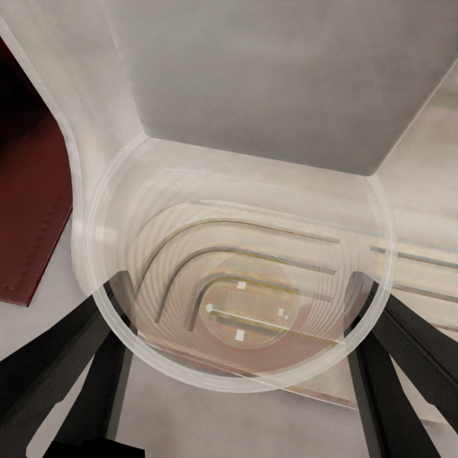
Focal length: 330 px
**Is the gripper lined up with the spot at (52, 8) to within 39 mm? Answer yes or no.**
no

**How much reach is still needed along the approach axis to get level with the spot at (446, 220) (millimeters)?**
55 mm

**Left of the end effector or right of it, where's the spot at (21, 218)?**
left

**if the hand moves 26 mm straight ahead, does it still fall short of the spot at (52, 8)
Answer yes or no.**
yes

